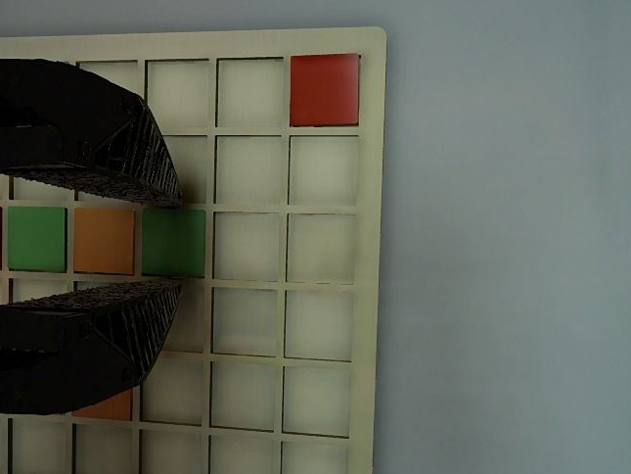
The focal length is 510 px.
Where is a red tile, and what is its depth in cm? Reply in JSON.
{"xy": [332, 104], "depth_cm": 18.8}
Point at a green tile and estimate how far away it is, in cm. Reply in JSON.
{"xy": [163, 236], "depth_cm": 19.9}
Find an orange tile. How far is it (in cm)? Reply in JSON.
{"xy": [94, 228], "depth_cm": 20.3}
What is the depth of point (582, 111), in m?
0.18
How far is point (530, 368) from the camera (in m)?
0.19
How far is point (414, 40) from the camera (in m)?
0.19
